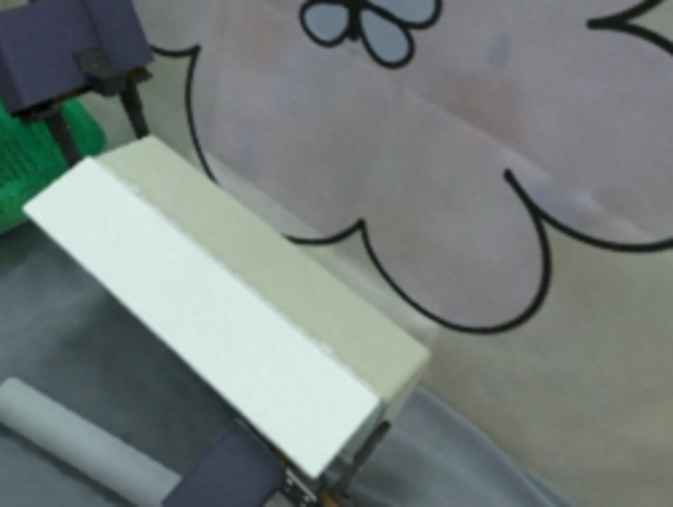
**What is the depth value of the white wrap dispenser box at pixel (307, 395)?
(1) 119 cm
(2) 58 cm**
(2) 58 cm

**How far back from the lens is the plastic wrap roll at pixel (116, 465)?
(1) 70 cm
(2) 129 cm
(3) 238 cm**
(1) 70 cm

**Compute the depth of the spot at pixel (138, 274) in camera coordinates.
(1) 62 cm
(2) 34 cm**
(1) 62 cm

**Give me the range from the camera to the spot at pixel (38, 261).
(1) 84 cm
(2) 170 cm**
(1) 84 cm

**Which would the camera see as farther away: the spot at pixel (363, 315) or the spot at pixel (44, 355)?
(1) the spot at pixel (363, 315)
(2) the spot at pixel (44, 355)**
(2) the spot at pixel (44, 355)

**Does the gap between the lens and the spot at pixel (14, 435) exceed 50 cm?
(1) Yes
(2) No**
(1) Yes

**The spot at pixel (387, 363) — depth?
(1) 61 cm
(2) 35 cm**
(1) 61 cm

